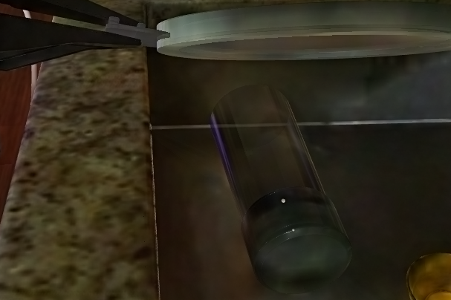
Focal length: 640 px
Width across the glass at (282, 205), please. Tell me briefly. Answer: About 7.2 cm, judging by the image.
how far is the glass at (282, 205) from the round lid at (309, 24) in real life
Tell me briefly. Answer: My estimate is 25.7 cm.
